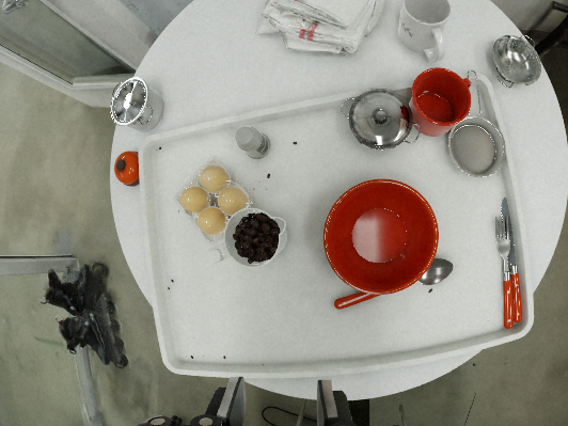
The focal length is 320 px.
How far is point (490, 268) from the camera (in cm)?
43.9
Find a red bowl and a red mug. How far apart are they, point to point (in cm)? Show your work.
Red bowl: at (358, 245), depth: about 48.1 cm
Red mug: at (440, 100), depth: about 49.8 cm
Gap in the image plane: about 27.3 cm
Depth gap = 49.8 - 48.1 = 1.7 cm
Straight-line distance = sqrt(gap in the image plane^2 + depth gap^2) = sqrt(27.3^2 + 1.7^2) = 27.4 cm
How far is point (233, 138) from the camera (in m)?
0.552
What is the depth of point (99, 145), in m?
1.490
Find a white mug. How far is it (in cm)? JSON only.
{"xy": [424, 32], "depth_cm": 45.5}
